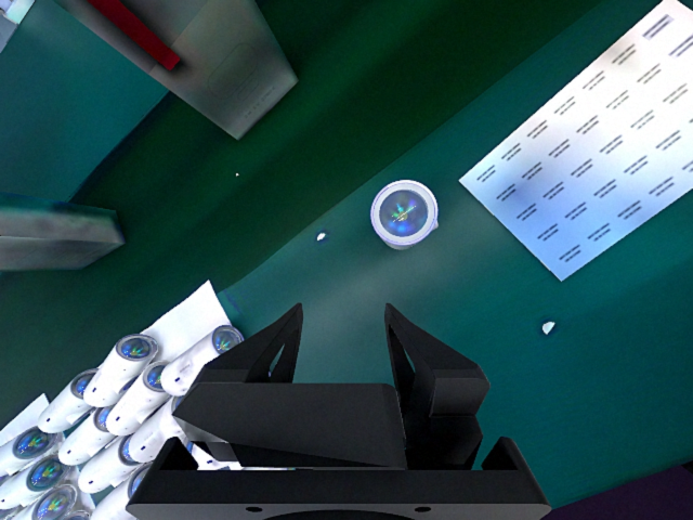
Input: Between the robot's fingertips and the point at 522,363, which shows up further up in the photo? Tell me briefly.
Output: In the photo, the robot's fingertips appear further up.
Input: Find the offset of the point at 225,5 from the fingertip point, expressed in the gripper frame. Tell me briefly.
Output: Head 10.1 centimeters left, 20.5 centimeters up and 14.9 centimeters forward.
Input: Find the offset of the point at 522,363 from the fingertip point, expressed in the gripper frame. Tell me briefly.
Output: Head 18.5 centimeters right, 9.9 centimeters down and 2.9 centimeters forward.
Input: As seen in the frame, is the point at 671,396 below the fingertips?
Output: Yes.
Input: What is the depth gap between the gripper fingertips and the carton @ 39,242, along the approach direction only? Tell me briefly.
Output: About 13.1 centimeters along the axis.
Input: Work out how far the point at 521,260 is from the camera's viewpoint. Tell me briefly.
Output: It's 22.8 centimeters away.
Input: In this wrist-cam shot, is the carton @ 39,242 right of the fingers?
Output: no
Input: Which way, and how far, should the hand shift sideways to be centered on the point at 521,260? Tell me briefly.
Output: It comes to 18.3 centimeters right.
